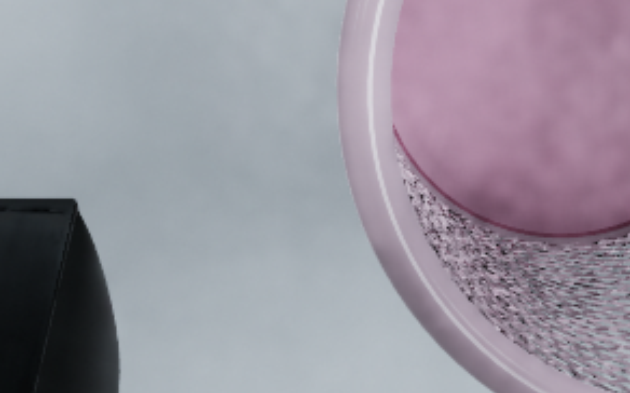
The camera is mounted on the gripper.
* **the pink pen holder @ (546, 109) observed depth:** 0.218 m.
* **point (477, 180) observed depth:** 0.221 m.
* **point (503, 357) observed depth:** 0.130 m.
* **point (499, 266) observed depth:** 0.187 m.
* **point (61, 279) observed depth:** 0.080 m.
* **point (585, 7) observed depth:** 0.215 m.
